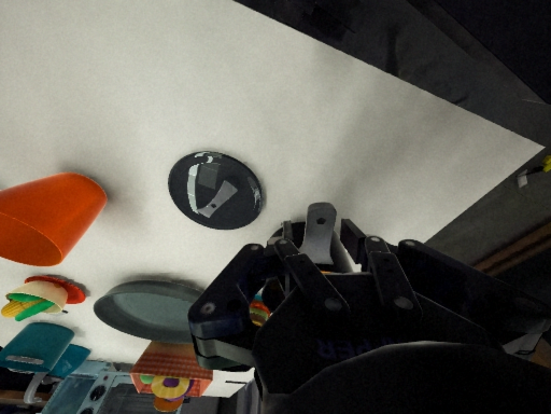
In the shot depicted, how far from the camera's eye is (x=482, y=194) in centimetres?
22.0

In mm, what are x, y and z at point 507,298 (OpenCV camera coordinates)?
(90, 35, 73)

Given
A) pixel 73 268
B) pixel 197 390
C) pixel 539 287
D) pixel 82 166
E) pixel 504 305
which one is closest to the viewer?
pixel 504 305

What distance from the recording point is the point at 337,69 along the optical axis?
14.9 centimetres

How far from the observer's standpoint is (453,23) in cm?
10.5

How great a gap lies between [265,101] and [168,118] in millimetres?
92

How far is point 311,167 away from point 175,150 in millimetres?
143

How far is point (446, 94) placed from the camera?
807mm

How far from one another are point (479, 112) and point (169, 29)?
126.6cm

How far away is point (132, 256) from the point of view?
0.31m

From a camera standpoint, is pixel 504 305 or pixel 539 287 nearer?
pixel 504 305

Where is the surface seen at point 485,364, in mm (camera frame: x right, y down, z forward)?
(36, 27, 32)

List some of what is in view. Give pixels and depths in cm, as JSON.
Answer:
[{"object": "red checkered basket", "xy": [151, 360], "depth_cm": 43.3}, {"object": "teal pot", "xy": [33, 341], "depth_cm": 45.4}, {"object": "black lid", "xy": [208, 184], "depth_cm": 20.4}, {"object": "orange cup", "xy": [31, 230], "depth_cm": 19.9}, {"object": "gray plate", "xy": [121, 312], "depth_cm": 41.2}, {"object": "small red plate", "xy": [80, 298], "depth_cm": 38.1}]

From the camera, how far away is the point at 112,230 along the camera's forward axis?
0.882 ft

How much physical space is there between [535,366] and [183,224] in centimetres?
28.6

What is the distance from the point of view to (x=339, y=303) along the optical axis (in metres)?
0.07

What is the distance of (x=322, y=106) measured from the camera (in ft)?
0.54

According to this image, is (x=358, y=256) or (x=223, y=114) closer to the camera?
(x=358, y=256)
